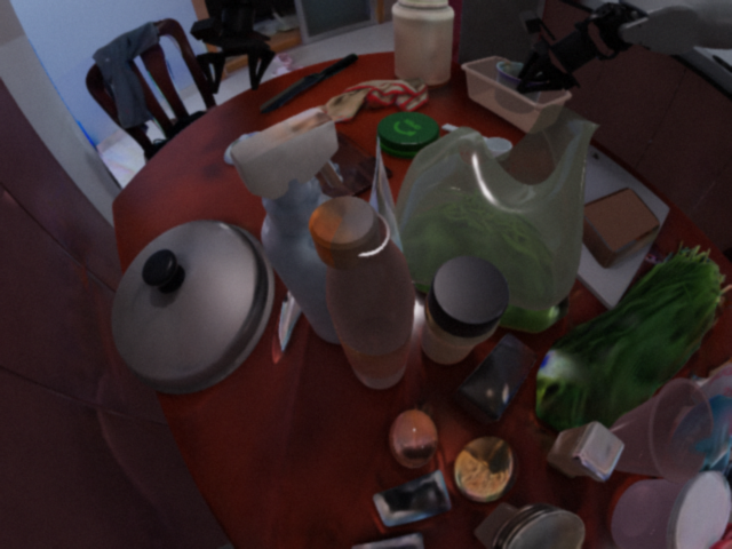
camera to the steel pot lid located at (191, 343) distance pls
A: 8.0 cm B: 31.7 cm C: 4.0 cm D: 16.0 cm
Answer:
B
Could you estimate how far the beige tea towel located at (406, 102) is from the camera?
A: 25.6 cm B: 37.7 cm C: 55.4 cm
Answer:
C
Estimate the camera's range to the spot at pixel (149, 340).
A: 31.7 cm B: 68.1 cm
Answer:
A
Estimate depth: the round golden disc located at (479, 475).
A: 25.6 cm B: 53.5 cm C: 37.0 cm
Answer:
A
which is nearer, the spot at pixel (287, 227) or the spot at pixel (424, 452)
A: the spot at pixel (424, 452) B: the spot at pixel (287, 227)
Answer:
B
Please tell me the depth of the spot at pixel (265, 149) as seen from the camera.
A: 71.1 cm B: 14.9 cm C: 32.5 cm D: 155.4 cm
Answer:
B
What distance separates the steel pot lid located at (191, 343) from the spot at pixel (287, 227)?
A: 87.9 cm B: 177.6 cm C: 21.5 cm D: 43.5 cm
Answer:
C
